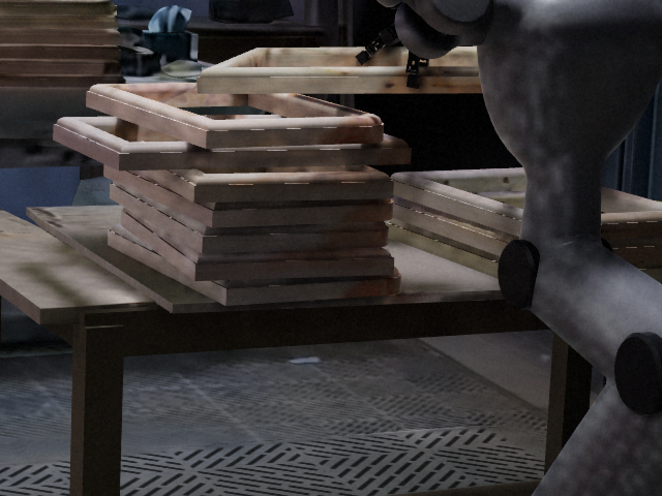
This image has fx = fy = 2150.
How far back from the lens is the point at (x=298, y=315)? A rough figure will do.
3.4 m
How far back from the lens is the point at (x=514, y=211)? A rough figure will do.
3.5 m
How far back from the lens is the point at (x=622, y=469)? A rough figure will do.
3.0 m
